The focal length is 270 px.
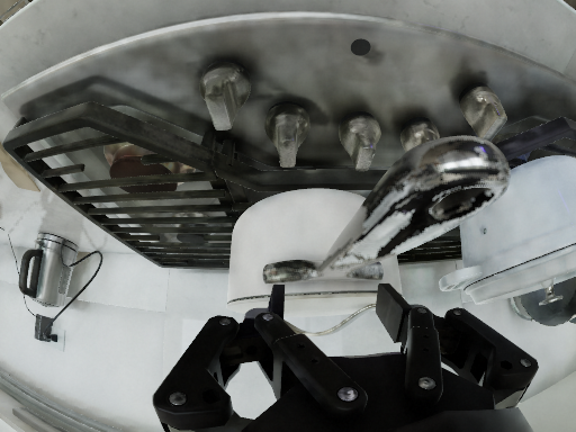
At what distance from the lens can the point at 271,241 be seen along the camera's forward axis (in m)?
0.240

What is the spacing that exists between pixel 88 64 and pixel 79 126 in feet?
0.180

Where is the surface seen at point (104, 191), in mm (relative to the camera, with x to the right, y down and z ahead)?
(-285, -37, 351)

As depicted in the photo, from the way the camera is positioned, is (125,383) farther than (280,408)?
Yes

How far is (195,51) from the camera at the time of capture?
0.559 feet

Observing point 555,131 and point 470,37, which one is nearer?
point 470,37

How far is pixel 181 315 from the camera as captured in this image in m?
0.596

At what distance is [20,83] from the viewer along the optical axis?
154mm

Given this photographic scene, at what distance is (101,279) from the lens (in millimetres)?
633

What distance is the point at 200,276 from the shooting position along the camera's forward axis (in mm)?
639

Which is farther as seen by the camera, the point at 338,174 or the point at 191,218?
the point at 191,218

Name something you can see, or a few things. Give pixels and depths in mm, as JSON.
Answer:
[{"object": "hob knob", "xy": [361, 151], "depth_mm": 218}, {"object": "white saucepan", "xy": [363, 236], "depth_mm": 71}]

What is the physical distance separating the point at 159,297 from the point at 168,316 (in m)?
0.056

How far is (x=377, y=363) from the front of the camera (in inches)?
3.38

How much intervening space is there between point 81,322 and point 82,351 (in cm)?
9.0

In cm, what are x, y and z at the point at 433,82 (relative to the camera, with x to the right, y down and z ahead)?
(12.7, -11.6, 19.2)

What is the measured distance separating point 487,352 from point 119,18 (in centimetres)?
29.8

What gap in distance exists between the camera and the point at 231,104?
183 millimetres
